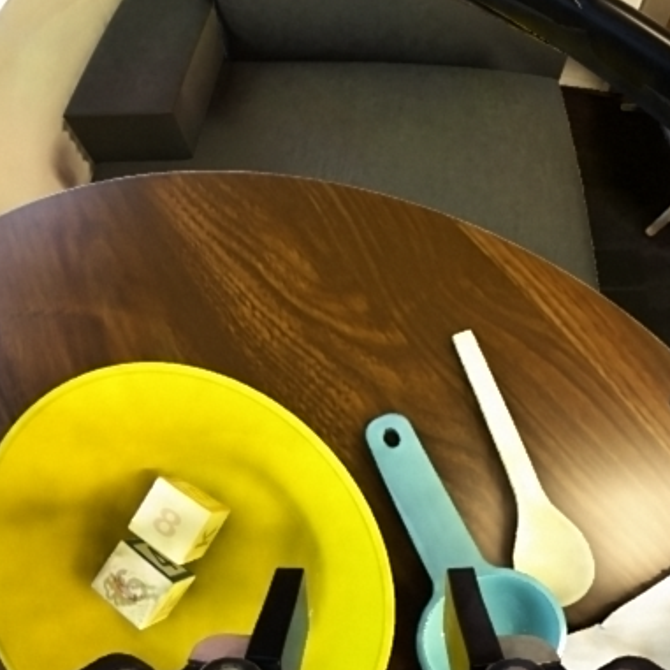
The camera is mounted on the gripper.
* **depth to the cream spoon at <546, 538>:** 222 mm
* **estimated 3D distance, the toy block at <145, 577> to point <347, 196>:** 225 mm
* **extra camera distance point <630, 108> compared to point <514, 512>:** 1219 mm
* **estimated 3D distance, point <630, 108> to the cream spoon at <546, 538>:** 1757 mm
